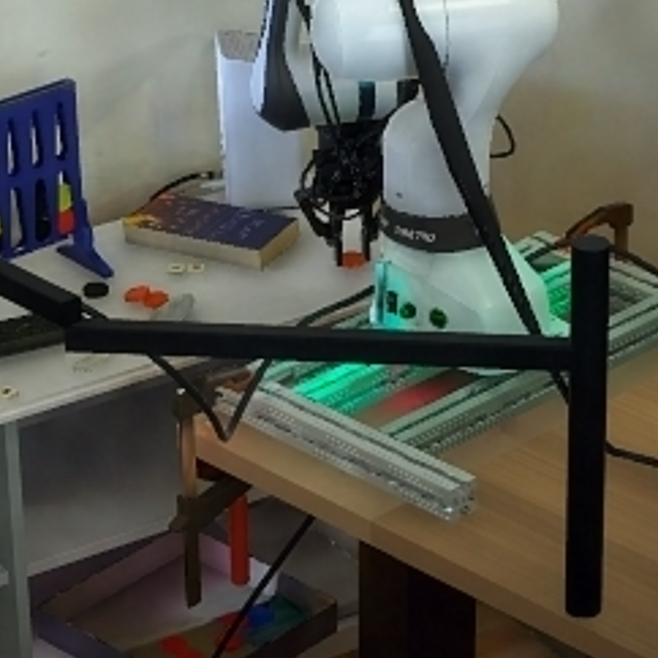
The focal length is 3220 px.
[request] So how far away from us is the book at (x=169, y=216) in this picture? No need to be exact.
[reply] It's 4.0 meters away.
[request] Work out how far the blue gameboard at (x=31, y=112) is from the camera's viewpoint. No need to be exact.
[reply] Looks like 3.8 meters.
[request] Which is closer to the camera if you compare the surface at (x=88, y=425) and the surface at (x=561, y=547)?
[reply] The surface at (x=561, y=547), it seems.
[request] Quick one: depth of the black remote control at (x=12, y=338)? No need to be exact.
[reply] 3.7 meters from the camera.
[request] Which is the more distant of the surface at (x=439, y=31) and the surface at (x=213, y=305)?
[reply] The surface at (x=213, y=305), I'd say.
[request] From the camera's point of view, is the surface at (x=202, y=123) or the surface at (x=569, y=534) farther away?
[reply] That would be the surface at (x=202, y=123).
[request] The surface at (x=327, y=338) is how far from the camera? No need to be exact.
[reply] Estimated at 2.9 meters.
